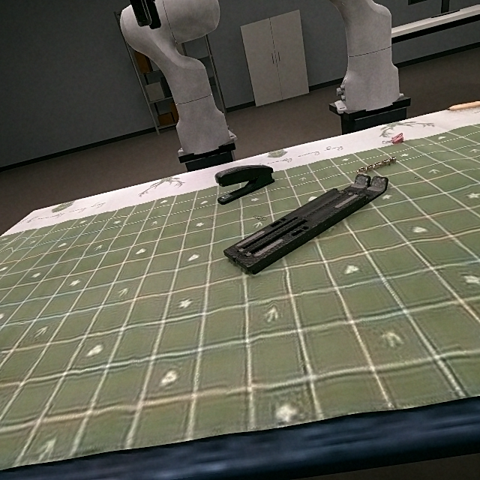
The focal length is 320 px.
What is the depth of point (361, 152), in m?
0.65
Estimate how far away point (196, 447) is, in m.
0.23
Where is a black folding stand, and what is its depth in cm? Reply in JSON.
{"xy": [253, 259], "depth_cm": 38.7}
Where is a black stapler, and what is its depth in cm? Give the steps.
Location: (224, 178)
Opposite edges: (237, 166), (249, 193)
Size in pixels = sqrt((249 - 237)^2 + (193 - 166)^2) = 30 px
Actual size: about 5.5 cm
Distance from the camera = focal length * actual size / size in pixels = 320 * 5.5 / 30 = 58.7 cm
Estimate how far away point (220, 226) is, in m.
0.52
